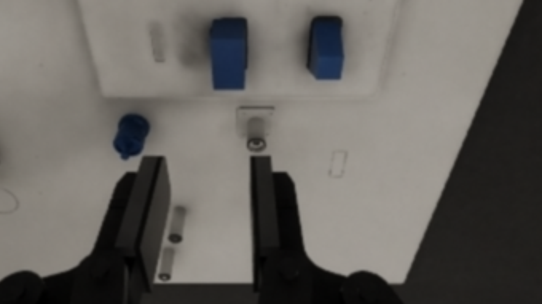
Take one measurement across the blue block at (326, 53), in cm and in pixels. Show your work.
Real span ~ 2.1 cm
Opposite edges: (326, 22), (326, 79)
Apparent span = 79 - 22 = 57 px
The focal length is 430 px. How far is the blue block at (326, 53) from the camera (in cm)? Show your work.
Depth = focal length * real span / apparent span = 430 * 2.1 / 57 = 15.8 cm
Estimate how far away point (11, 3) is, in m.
0.164
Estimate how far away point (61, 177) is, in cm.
22.3
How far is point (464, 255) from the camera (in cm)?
27.7
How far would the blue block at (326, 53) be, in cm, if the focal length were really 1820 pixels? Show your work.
Depth = focal length * real span / apparent span = 1820 * 2.1 / 57 = 67.1 cm
